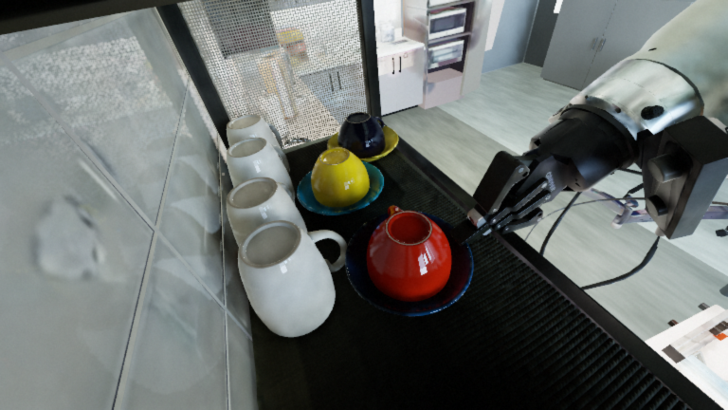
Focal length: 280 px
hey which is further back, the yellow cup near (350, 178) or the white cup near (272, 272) The yellow cup.
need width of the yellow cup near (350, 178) 85 millimeters.
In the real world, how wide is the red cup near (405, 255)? 87 millimeters.
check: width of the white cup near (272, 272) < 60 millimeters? No.
